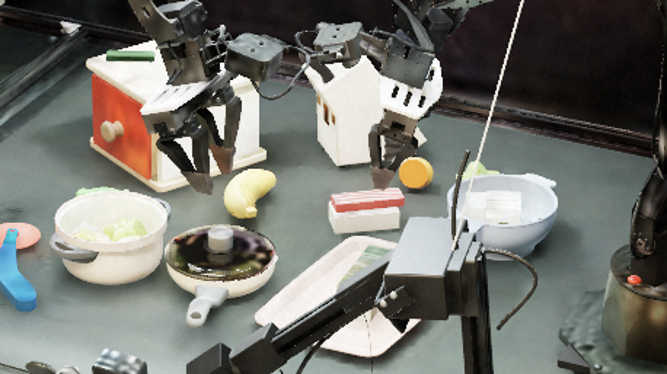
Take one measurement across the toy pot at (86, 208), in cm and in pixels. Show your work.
Physical size ≈ 11.5 cm
Opposite edges: (55, 226), (162, 247)
Size in the image = √((162 - 55)² + (247 - 226)²) = 109 px
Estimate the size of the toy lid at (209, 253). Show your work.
Physical size ≈ 11.5 cm
Opposite edges: (164, 253), (274, 253)
Size in the image = 274 - 164 = 110 px
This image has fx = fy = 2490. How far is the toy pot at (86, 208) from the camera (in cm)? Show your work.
Depth = focal length · physical size / size in the image = 2490 · 11.5 / 109 = 262.7 cm
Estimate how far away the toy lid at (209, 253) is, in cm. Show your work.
Depth = focal length · physical size / size in the image = 2490 · 11.5 / 110 = 260.3 cm
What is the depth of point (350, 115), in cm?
282.1
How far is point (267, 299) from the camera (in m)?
2.588
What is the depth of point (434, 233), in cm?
193.7
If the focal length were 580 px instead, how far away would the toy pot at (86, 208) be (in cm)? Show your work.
Depth = focal length · physical size / size in the image = 580 · 11.5 / 109 = 61.2 cm
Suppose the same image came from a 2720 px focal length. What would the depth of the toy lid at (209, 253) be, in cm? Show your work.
Depth = focal length · physical size / size in the image = 2720 · 11.5 / 110 = 284.4 cm
